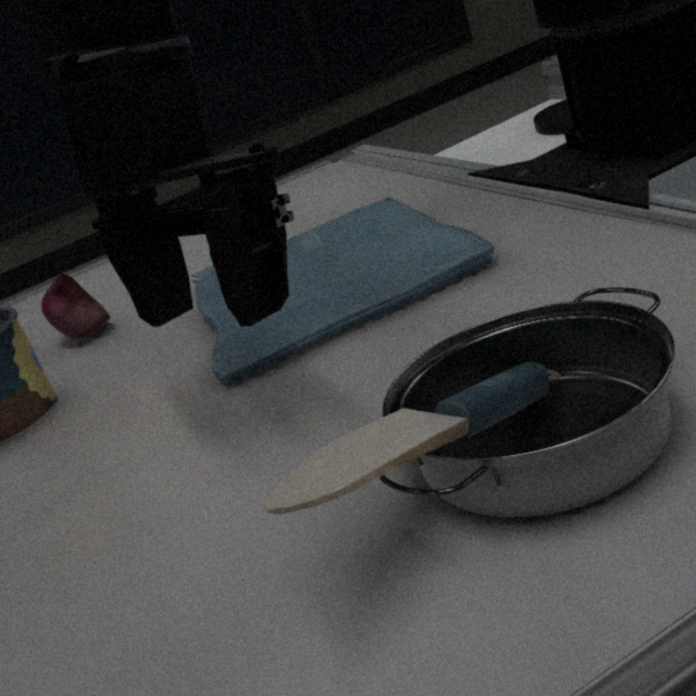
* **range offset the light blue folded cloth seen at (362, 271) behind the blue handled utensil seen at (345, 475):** 25.0 centimeters
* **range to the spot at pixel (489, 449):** 32.8 centimeters
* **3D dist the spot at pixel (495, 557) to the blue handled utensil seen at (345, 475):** 5.7 centimeters
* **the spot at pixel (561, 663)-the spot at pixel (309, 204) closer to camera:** the spot at pixel (561, 663)
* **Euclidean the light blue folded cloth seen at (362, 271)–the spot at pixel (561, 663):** 30.4 centimeters
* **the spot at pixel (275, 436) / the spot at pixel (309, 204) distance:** 34.6 centimeters
